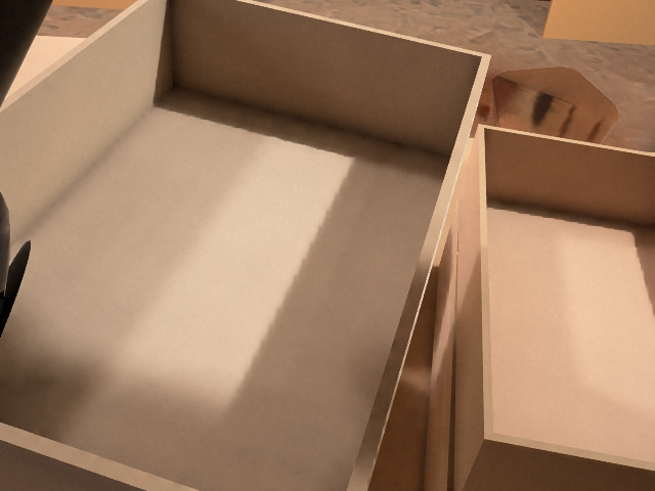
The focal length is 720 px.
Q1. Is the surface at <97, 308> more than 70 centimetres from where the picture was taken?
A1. no

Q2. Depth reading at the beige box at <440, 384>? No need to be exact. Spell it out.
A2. sixty-one centimetres

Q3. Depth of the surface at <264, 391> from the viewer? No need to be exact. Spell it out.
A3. thirty-five centimetres

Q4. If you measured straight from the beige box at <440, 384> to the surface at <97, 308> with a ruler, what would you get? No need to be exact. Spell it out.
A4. thirty-three centimetres

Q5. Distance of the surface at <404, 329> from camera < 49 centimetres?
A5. yes

